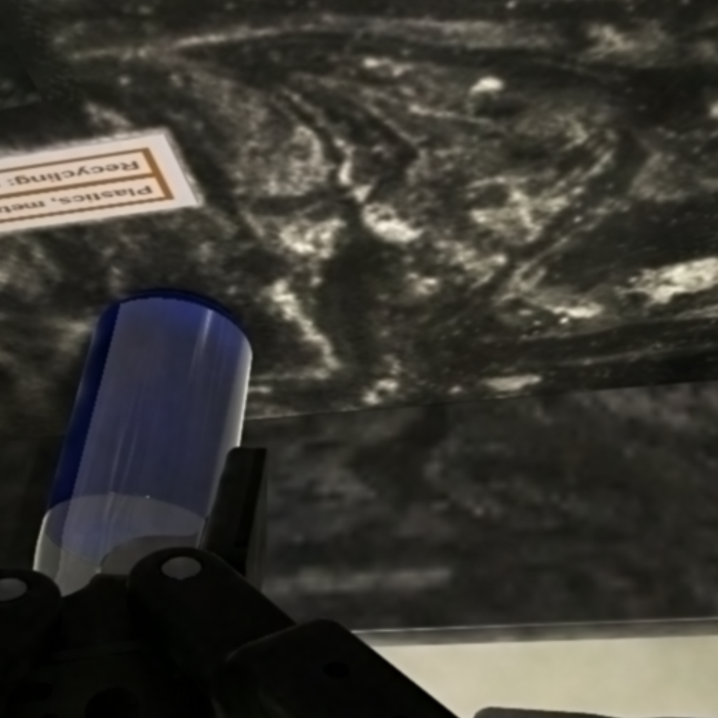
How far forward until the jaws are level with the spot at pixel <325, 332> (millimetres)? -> Roughly 212 millimetres.
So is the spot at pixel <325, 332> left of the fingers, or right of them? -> It's left for the spot at pixel <325, 332>.
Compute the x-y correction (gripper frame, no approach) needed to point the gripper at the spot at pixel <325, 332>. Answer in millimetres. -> The gripper should go 38 millimetres to the left and 34 millimetres down.
